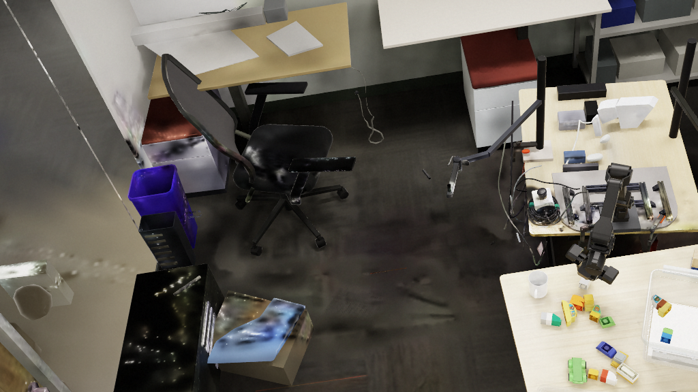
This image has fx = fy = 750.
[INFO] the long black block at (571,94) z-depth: 3.5 metres.
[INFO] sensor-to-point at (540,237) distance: 4.0 metres.
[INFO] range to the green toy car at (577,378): 2.5 metres.
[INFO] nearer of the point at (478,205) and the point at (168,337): The point at (168,337).
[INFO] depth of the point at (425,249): 4.1 metres.
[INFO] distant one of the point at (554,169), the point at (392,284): The point at (392,284).
